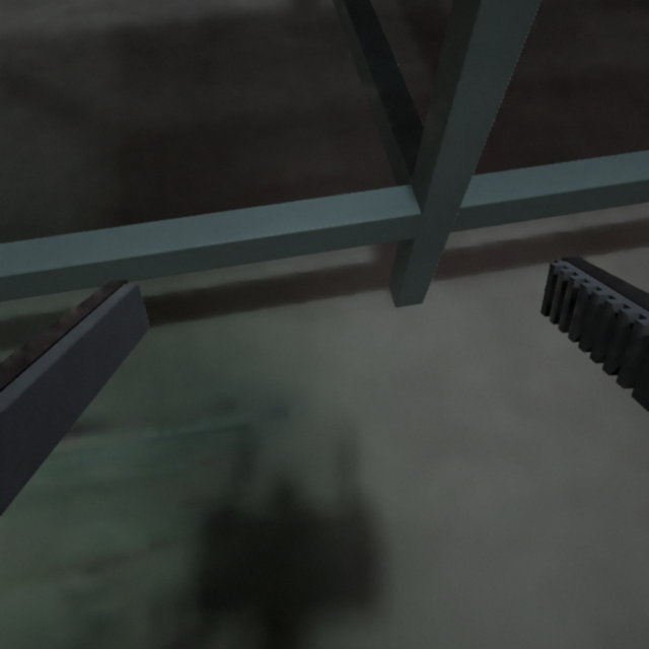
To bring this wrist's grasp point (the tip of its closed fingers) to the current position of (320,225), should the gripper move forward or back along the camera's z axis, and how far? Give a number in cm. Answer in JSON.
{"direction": "forward", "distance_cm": 31.2}

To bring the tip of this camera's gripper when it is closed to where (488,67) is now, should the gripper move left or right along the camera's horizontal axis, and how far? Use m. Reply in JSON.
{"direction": "right", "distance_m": 0.107}

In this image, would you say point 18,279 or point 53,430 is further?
point 18,279

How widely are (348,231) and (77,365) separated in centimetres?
36.8

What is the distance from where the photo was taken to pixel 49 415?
0.064m

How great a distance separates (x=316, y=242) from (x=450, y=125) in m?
0.162

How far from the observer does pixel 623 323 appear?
0.070m

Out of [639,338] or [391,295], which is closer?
[639,338]

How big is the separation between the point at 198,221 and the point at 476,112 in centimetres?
26.2

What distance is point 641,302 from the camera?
72 millimetres

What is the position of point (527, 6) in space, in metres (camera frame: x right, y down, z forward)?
(0.124, -0.194, 0.258)

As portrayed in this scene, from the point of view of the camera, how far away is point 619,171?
43.6 cm

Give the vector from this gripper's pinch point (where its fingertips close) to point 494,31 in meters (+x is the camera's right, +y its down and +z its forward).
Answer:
(0.103, -0.179, 0.171)

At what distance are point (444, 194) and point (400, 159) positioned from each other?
0.089m

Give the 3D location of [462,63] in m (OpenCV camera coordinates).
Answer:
(0.093, -0.175, 0.284)

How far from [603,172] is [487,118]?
196 millimetres

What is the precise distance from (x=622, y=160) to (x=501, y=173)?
5.13 inches

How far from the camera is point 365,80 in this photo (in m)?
0.544

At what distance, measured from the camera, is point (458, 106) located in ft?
1.026

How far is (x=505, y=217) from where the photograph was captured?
17.52 inches

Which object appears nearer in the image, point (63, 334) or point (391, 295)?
point (63, 334)

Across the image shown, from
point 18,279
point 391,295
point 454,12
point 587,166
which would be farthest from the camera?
point 391,295

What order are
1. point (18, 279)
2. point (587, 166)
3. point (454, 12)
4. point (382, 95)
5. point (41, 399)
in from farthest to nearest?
point (382, 95)
point (587, 166)
point (18, 279)
point (454, 12)
point (41, 399)

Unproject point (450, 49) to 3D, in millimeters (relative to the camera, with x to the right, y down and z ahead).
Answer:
(89, -194, 298)

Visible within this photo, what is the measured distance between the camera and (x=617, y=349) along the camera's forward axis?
2.84 inches

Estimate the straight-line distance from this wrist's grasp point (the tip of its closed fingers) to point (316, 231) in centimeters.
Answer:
32.5

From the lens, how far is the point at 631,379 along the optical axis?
2.74 inches
